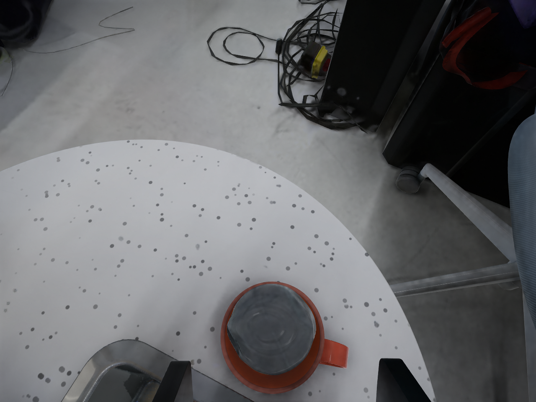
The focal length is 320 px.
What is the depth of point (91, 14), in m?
1.284
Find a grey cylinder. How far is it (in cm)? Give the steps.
Pixel: (266, 326)
Endpoints: (240, 297), (303, 360)
Size in the image = sqrt((303 - 240)**2 + (360 - 297)**2) = 89 px
Real size ~ 4.2 cm
Depth = focal length * real size / size in the image = 320 * 4.2 / 89 = 15.1 cm
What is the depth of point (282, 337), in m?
0.157
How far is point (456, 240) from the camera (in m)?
0.854
